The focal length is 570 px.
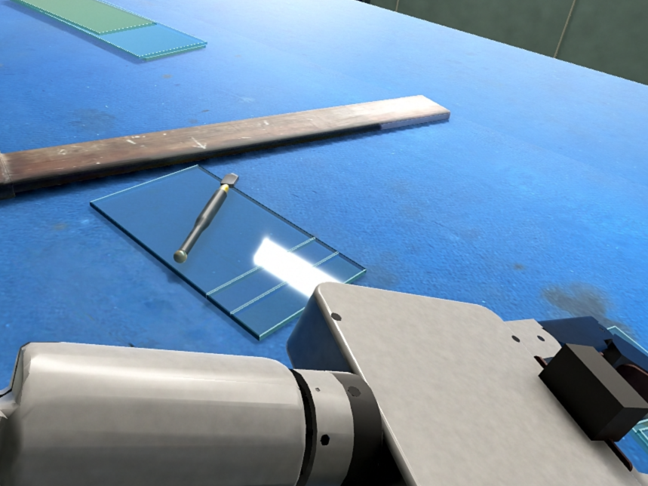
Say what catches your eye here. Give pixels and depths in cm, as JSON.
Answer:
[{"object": "clear glass strip", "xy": [267, 318], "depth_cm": 47.4}]

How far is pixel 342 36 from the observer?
1206 millimetres

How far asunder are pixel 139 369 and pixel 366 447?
8.6 centimetres

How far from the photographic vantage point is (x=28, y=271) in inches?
19.44

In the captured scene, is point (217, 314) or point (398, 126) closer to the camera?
point (217, 314)

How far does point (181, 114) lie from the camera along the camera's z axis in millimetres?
798

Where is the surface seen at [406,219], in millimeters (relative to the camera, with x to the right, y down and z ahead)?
(93, -26, 638)

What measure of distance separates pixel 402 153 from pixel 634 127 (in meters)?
0.452

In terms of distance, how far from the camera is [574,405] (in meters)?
0.271

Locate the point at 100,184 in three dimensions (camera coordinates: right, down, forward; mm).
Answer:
(-247, -65, 624)

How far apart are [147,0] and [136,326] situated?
104.4 cm

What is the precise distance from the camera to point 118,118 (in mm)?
764

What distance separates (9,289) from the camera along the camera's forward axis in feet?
1.550

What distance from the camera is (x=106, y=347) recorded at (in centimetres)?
17.8

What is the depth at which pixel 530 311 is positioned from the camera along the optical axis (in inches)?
20.92

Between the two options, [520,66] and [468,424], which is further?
[520,66]

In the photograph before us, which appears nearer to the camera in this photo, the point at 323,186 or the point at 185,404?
the point at 185,404

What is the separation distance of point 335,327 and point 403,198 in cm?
44.6
